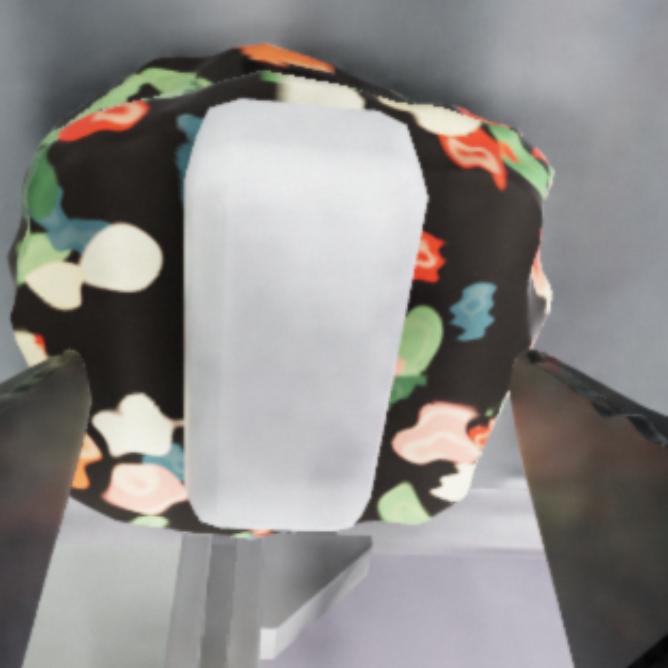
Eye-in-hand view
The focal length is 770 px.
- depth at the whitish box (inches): 6
